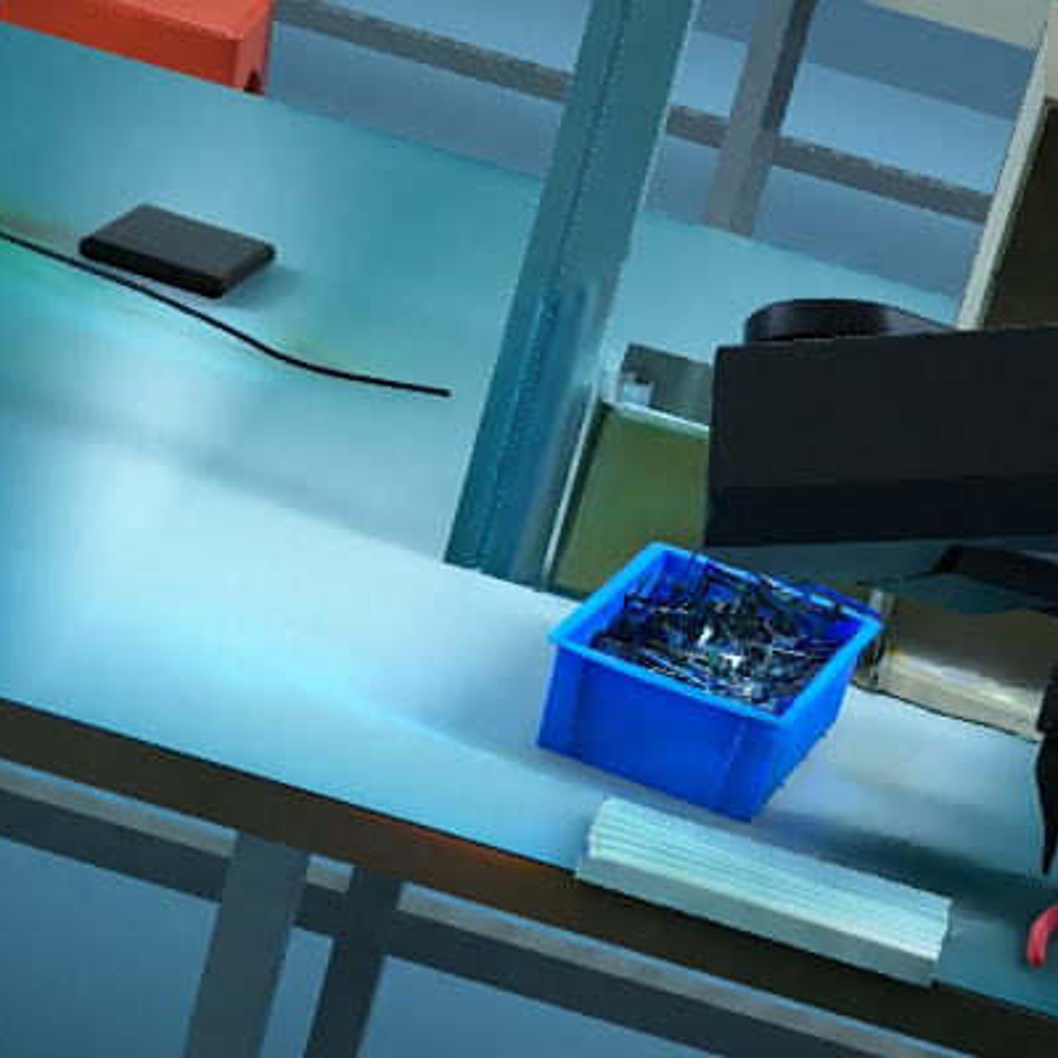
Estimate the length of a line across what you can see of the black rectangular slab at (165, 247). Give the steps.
Actual size ≈ 10.4 cm
Opposite edges: (103, 227), (252, 275)
Apparent size = √((252 - 103)² + (275 - 227)²) = 157 px
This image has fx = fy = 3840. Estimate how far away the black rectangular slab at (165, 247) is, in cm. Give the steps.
Depth = focal length × actual size / apparent size = 3840 × 10.4 / 157 = 254.4 cm
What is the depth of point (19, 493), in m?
2.128
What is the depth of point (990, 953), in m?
1.884
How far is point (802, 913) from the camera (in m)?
1.832
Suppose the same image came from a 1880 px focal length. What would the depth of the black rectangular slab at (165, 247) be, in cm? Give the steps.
Depth = focal length × actual size / apparent size = 1880 × 10.4 / 157 = 124.5 cm
